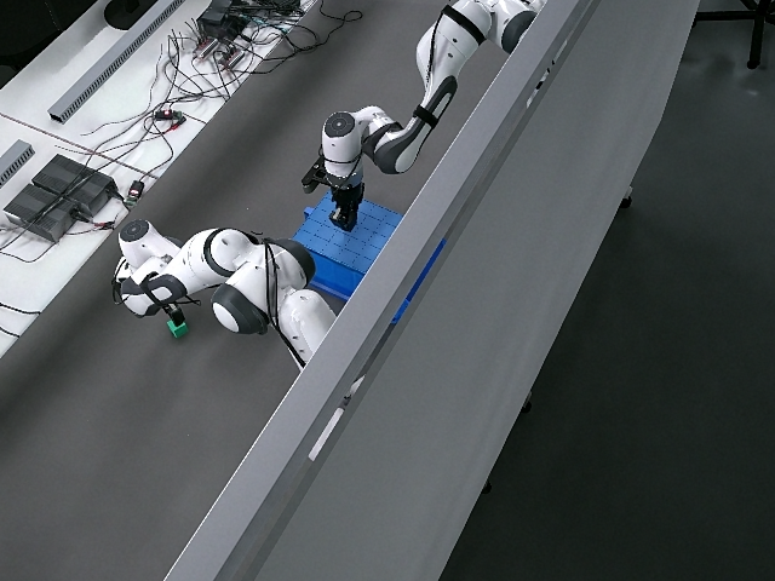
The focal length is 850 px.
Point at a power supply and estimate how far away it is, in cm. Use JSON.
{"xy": [22, 213], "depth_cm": 241.6}
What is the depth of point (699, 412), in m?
2.87
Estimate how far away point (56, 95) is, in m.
2.77
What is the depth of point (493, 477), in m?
2.77
